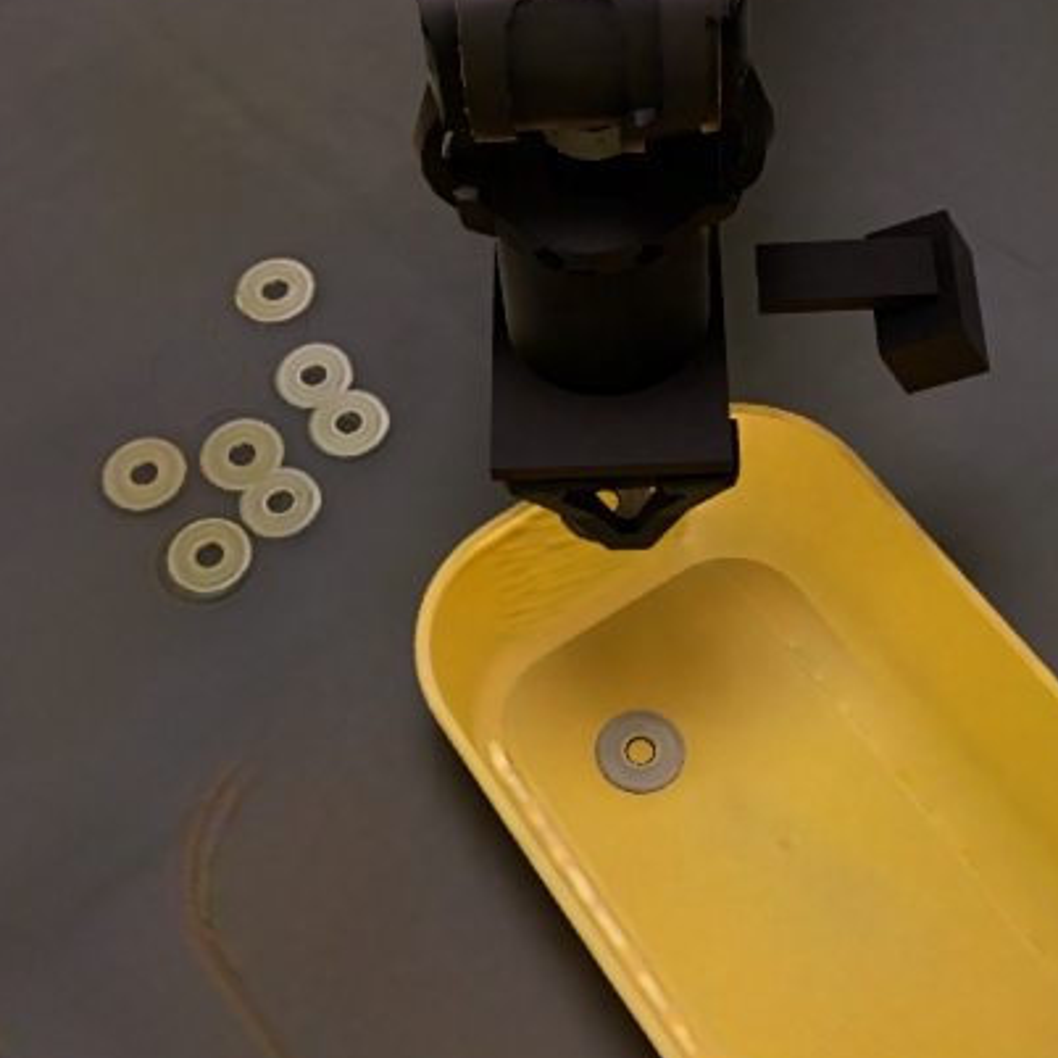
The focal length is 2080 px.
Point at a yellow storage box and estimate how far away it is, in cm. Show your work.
Pixel: (990, 909)
Endpoints: (587, 945), (1028, 647)
Size in pixels = √((1028 − 587)² + (945 − 647)²) = 532 px
Actual size ≈ 16.9 cm
Distance from the camera = focal length × actual size ÷ size in pixels = 2080 × 16.9 ÷ 532 = 66.1 cm
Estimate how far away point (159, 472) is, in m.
0.792
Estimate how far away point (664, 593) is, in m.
0.741
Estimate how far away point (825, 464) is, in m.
0.702
